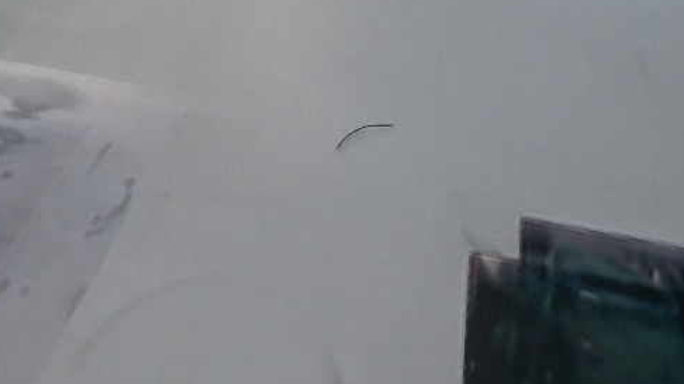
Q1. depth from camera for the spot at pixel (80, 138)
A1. Roughly 314 mm

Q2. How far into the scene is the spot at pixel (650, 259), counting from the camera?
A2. Roughly 298 mm

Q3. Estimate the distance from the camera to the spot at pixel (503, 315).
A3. Roughly 271 mm

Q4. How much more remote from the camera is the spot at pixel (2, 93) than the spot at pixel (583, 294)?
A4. Roughly 48 mm

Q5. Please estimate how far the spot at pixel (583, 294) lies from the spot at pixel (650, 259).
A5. Roughly 42 mm

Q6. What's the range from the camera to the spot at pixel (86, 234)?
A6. Roughly 276 mm

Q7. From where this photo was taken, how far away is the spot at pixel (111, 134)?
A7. Roughly 318 mm

